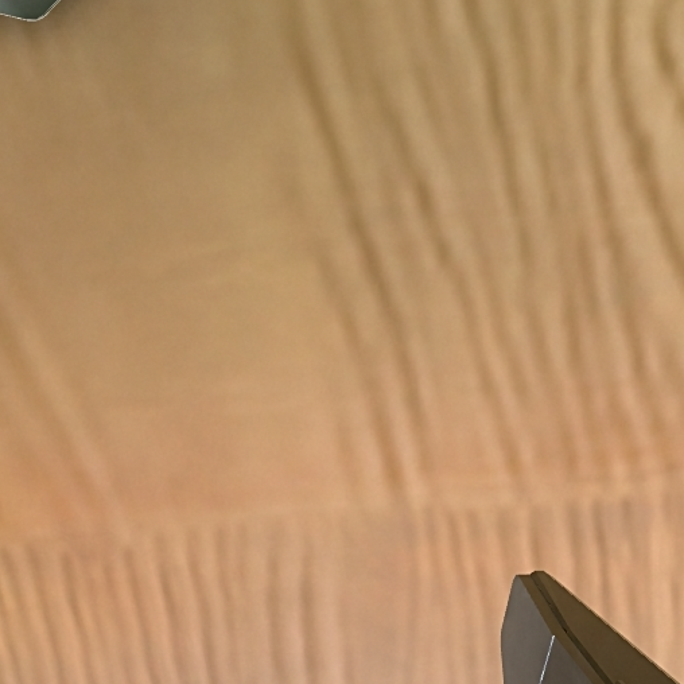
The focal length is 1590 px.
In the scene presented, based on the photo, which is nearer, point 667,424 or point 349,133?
point 349,133

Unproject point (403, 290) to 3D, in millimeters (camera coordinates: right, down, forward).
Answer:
(9, -8, 243)

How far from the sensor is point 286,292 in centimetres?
24.2

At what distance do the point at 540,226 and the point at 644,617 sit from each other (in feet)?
0.269

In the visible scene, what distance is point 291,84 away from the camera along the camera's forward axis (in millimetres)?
223

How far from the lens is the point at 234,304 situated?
0.797ft

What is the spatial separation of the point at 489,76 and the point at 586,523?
0.084 m

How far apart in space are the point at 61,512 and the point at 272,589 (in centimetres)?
3.9

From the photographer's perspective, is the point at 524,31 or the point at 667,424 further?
the point at 667,424

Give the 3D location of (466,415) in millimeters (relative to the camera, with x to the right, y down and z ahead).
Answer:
(20, 12, 256)

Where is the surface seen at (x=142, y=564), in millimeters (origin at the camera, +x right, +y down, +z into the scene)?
(-34, 38, 271)

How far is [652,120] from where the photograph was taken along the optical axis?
228 mm

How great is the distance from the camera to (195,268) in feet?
0.785

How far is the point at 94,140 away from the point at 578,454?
0.308ft

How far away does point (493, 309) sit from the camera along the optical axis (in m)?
0.245

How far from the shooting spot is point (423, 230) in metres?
0.237

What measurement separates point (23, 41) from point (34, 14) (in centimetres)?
1.3

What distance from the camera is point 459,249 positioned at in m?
0.239

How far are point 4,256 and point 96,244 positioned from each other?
0.046 ft

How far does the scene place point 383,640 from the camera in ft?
0.926
